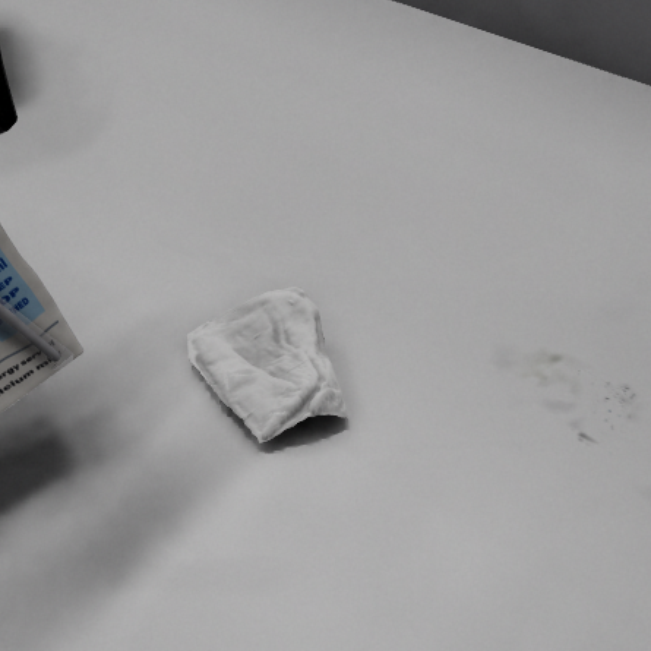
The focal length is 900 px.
Measured from the camera, pixel column 638, row 443 is 36.9 centimetres away.
Measured from the camera, pixel column 95, row 482 is 34.9 centimetres away.
Measured from the camera, pixel column 78, row 128 is 52.8 centimetres away.
Measured from the camera, pixel column 108, row 29 is 61.4 centimetres away.
Measured from the camera, pixel column 10, row 246 is 31.1 centimetres away.
Measured from the camera, pixel column 499, row 166 is 51.0 centimetres away.
The camera is separated from pixel column 571, row 410 by 38.1 centimetres.
